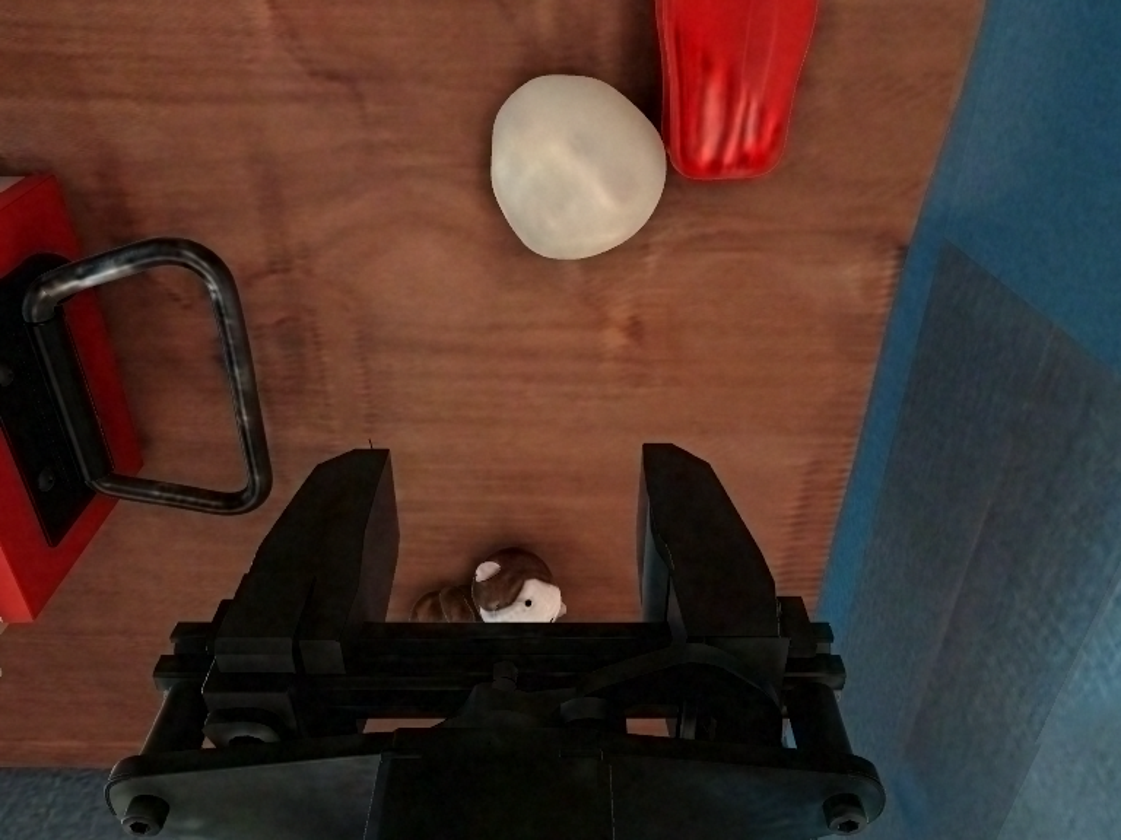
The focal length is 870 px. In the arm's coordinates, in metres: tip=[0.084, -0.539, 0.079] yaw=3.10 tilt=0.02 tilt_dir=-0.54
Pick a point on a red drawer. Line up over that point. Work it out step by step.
Red drawer: pixel (47, 420)
Where the gripper would land: (539, 253)
Offset right in the picture: about -0.154 m
Offset up in the picture: about -0.048 m
Picture right, in the arm's axes = (cos(yaw), sin(yaw)) = (cos(3.10), sin(3.10)) = (-0.999, 0.042)
Picture up, in the arm's axes = (-sin(yaw), cos(yaw)) = (-0.042, -0.999)
Move = offset right * picture right + offset up * picture up = -0.154 * (-0.999, 0.042) + (-0.048) * (-0.042, -0.999) = (0.156, 0.041) m
New position = tip + move = (0.084, -0.539) + (0.156, 0.041) = (0.240, -0.498) m
Length of the move = sqrt(0.156^2 + 0.041^2) = 0.161 m
Lined up before moving (within 0.02 m)? 0.161 >= 0.02, so no
